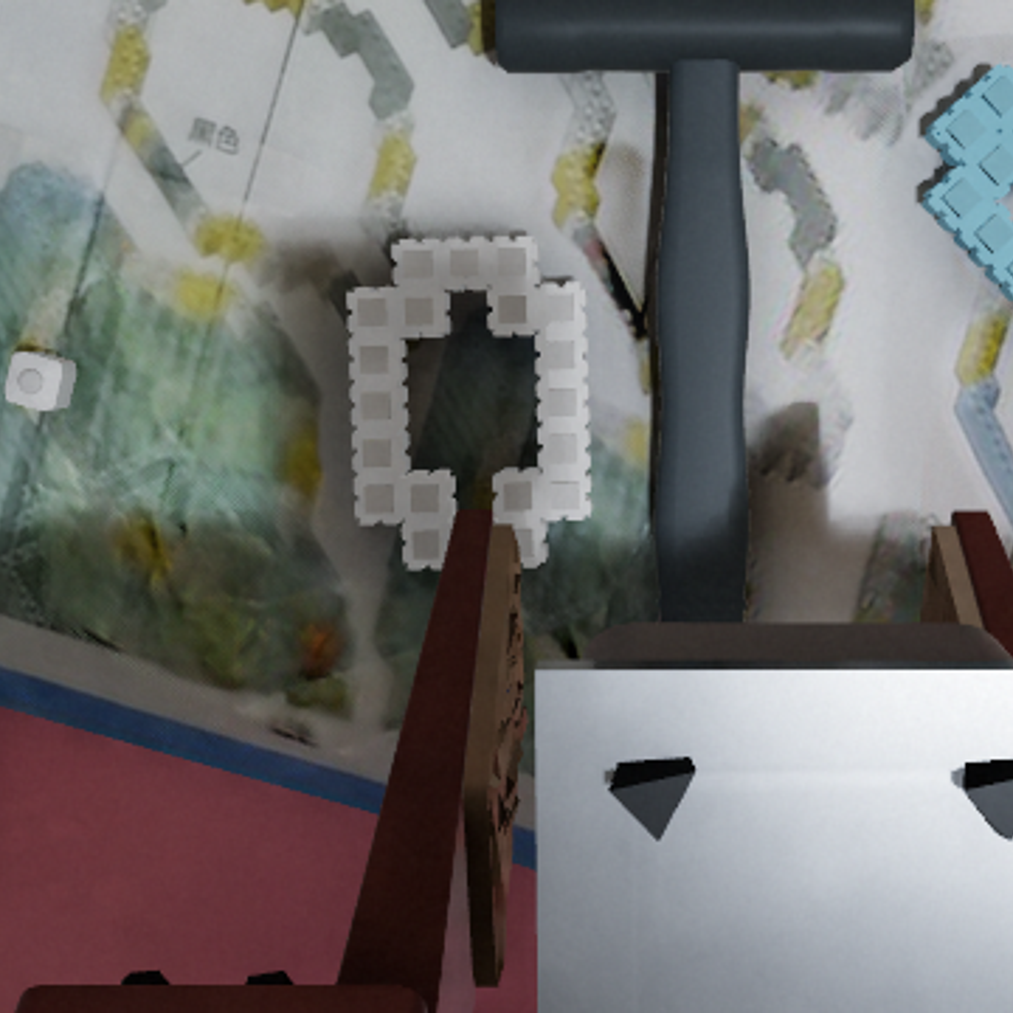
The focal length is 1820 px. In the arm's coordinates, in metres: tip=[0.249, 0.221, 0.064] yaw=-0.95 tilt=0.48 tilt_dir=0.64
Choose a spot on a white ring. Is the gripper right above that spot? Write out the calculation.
White ring: at (417, 265)
Going straight down, the gripper lands at: (706, 564)
Error right in the picture ~ -0.034 m
Error up in the picture ~ 0.037 m
Picture right, in the arm's axes = (cos(yaw), sin(yaw)) = (cos(-0.95), sin(-0.95)) = (0.582, -0.813)
Picture up, in the arm's axes = (-sin(yaw), cos(yaw)) = (0.813, 0.582)
Move = error right * picture right + error up * picture up = -0.034 * (0.582, -0.813) + 0.037 * (0.813, 0.582) = (0.010, 0.049) m
New position = tip + move = (0.249, 0.221) + (0.010, 0.049) = (0.259, 0.270) m
Distance to move = sqrt(0.010**2 + 0.049**2) = 0.050 m
Lined up (within 0.02 m)? 0.050 >= 0.02, so no
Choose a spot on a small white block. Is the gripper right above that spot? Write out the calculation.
Small white block: at (54, 381)
Going straight down, the gripper lands at: (706, 564)
Error right in the picture ~ -0.078 m
Error up in the picture ~ 0.023 m
Picture right, in the arm's axes = (cos(yaw), sin(yaw)) = (cos(-0.95), sin(-0.95)) = (0.582, -0.813)
Picture up, in the arm's axes = (-sin(yaw), cos(yaw)) = (0.813, 0.582)
Move = error right * picture right + error up * picture up = -0.078 * (0.582, -0.813) + 0.023 * (0.813, 0.582) = (-0.027, 0.077) m
New position = tip + move = (0.249, 0.221) + (-0.027, 0.077) = (0.222, 0.298) m
Distance to move = sqrt((-0.027)**2 + 0.077**2) = 0.082 m
Lined up (within 0.02 m)? 0.082 >= 0.02, so no
